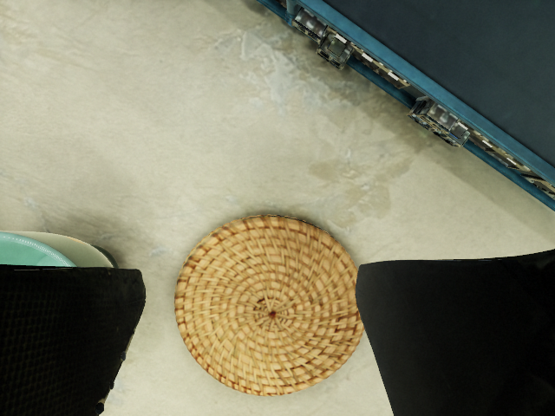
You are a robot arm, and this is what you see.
To bring the tool in line with pixel [101, 94], nudge it left.
To grasp pixel [137, 406], the jaws have to slide left.
In the gripper's forward direction, the gap from the tips to the brown woven coaster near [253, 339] measures 4.9 cm.
Counting only the direction the gripper points, pixel [137, 406] is ahead of the jaw tips by 3.8 cm.
The fingertips would draw level with pixel [465, 183] after a forward move of 8.6 cm.
